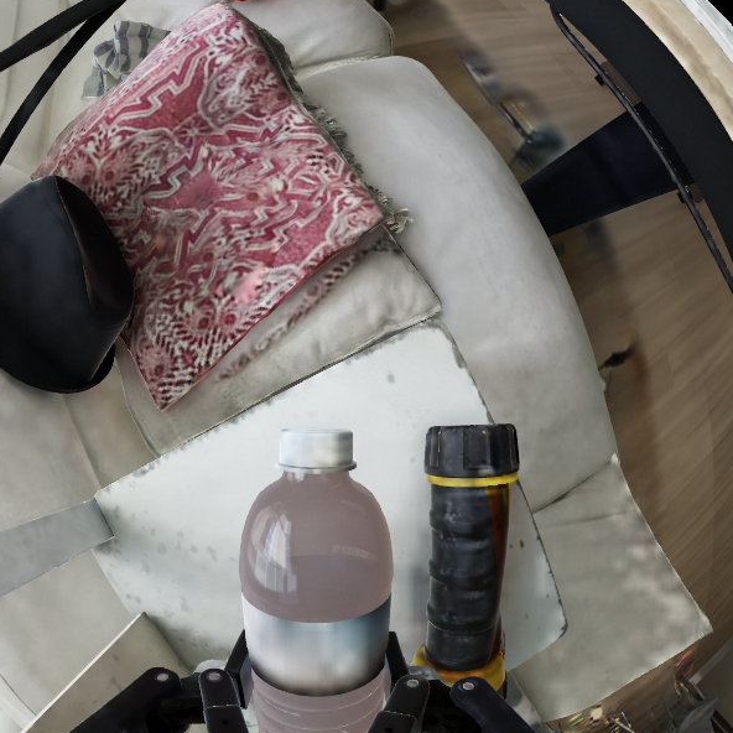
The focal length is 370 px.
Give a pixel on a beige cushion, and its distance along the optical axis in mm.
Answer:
(294,338), 389 mm

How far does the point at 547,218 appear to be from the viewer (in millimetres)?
635

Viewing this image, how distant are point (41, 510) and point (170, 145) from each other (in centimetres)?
39.1

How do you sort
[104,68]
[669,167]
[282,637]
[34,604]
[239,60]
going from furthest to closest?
[104,68], [239,60], [669,167], [34,604], [282,637]

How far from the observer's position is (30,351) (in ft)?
0.839

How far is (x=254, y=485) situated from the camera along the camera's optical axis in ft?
0.666

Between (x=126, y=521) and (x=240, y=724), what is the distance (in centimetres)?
17.9

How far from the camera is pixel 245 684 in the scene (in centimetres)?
10.0

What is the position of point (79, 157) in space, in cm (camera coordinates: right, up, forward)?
(-31.8, 24.8, 28.7)

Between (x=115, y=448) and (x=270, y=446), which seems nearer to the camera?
(x=270, y=446)

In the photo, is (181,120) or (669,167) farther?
(181,120)

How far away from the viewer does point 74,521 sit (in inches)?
6.39

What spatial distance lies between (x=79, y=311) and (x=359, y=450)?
0.282m

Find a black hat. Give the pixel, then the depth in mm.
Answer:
(15, 282), 230 mm

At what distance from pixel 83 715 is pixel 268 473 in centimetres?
18.3

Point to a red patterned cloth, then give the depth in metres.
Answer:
(191, 104), 0.303 metres

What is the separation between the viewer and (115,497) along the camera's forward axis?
19.4cm

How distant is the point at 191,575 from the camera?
0.634 ft

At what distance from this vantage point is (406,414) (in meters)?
0.214

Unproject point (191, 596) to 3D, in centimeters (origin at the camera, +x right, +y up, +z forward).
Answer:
(-11.4, -15.1, 19.2)
